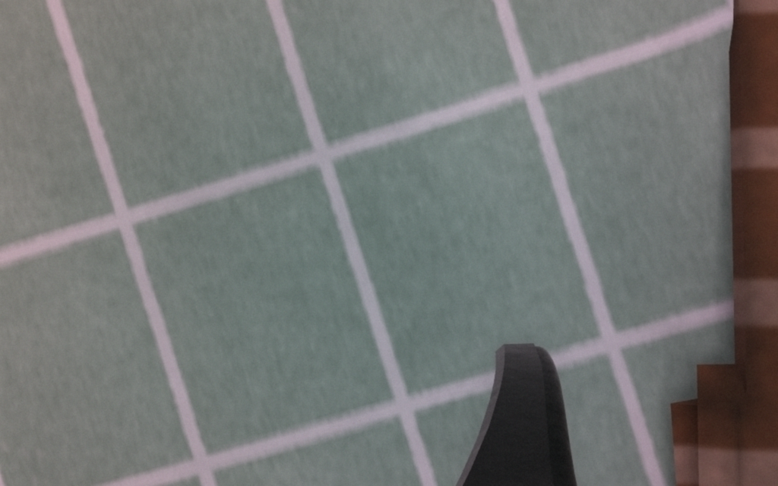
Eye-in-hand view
The fingertips will meet the spot at (x=676, y=185) after a gripper-frame move of 0.0 cm left, 1.1 cm up and 4.7 cm forward.
The lateral shift required before the jaws line up with the spot at (x=605, y=381) is 1.2 cm left.
